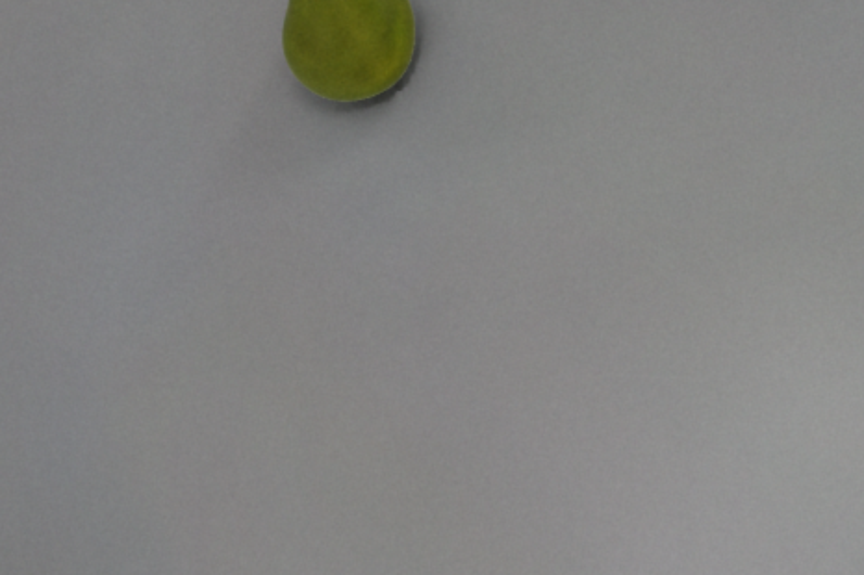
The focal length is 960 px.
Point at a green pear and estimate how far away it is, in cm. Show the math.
Location: (351, 25)
Edges: (287, 7), (415, 23)
Size in the image = √((415 - 287)² + (23 - 7)²) = 129 px
Real size ≈ 6.8 cm
Distance from the camera = focal length × real size / size in the image = 960 × 6.8 / 129 = 50.6 cm
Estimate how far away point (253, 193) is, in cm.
53.5
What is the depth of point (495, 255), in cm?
50.3
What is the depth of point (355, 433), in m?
0.494
